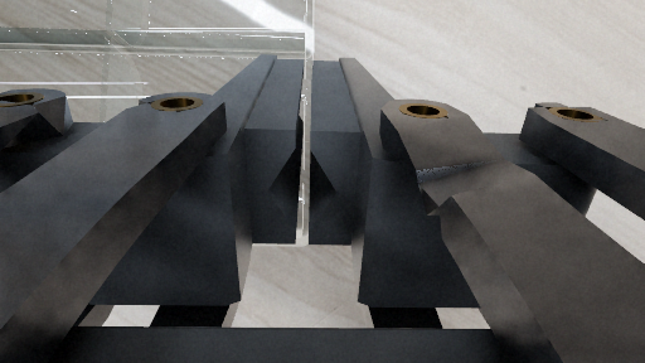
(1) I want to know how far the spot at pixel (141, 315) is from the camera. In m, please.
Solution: approx. 0.132 meters
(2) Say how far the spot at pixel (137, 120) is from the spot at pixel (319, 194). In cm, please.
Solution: approx. 3.6 centimeters
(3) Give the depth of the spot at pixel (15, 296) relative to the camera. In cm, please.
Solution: approx. 1.8 centimeters
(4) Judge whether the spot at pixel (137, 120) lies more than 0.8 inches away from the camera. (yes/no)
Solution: yes
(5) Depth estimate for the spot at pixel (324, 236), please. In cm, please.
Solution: approx. 6.5 centimeters
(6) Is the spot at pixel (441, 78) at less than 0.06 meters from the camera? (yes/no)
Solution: no
